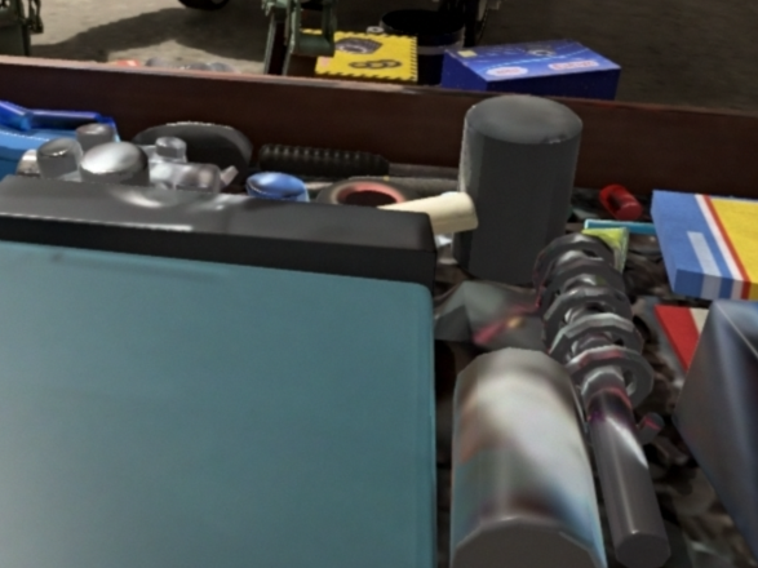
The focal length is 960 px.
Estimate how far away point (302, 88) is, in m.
0.670
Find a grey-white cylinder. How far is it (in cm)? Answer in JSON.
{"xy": [504, 492], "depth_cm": 30.6}
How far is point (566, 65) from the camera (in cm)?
94.7
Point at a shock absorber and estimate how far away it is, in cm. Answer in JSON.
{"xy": [588, 336], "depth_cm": 41.0}
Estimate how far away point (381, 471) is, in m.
0.336
